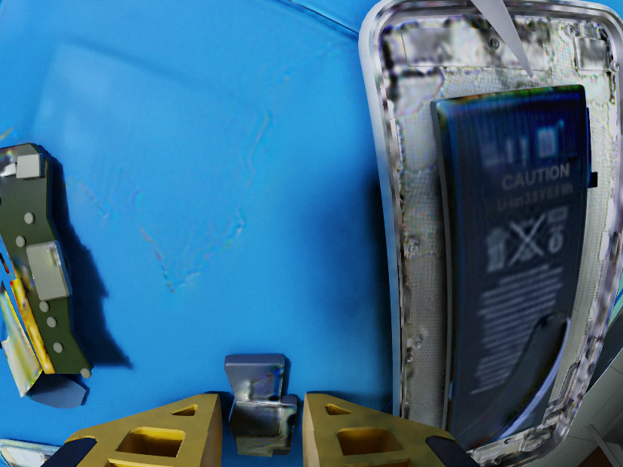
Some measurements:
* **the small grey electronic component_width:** 0.6 inches
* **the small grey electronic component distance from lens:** 3.2 inches
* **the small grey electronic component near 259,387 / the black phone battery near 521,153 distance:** 2.8 inches
